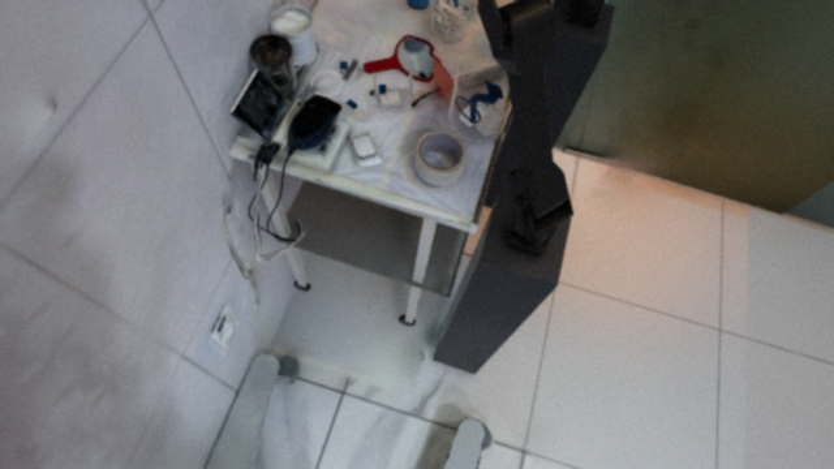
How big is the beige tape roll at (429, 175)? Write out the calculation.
Physical size ≈ 10.3 cm
Opposite edges: (441, 130), (441, 186)
Size in pixels = 186 - 130 = 56 px
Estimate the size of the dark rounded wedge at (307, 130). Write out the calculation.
Physical size ≈ 12.3 cm
Opposite edges: (294, 152), (328, 97)
Size in pixels = sqrt((328 - 294)^2 + (152 - 97)^2) = 65 px
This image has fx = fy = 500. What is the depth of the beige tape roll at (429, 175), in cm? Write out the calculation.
Depth = focal length * physical size / size in pixels = 500 * 10.3 / 56 = 92.0 cm
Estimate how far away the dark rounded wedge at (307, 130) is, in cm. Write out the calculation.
Depth = focal length * physical size / size in pixels = 500 * 12.3 / 65 = 94.6 cm
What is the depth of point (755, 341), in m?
1.70
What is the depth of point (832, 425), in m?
1.59
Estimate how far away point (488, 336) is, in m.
1.21
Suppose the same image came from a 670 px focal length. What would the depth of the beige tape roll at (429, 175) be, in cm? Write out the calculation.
Depth = focal length * physical size / size in pixels = 670 * 10.3 / 56 = 123.2 cm
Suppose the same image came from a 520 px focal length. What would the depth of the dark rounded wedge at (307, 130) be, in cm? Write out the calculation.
Depth = focal length * physical size / size in pixels = 520 * 12.3 / 65 = 98.4 cm
